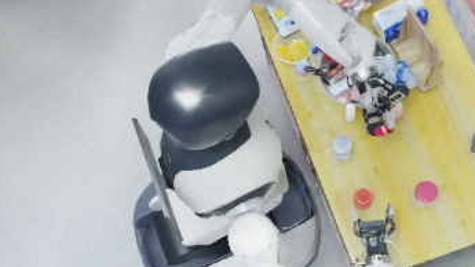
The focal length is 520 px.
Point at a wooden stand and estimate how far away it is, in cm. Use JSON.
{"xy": [410, 50], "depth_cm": 172.1}
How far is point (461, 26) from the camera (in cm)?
210.5
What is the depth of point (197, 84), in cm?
90.1
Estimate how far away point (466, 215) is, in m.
1.592
